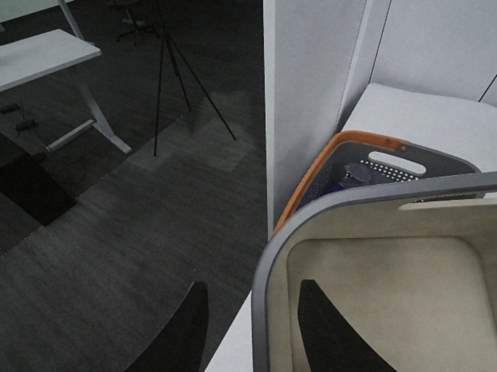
tool tip to the surface at (351, 311) along axis = 128 mm
the surface at (475, 269) left-right relation to gripper = right
range to the surface at (324, 215) from gripper tips = 61 mm
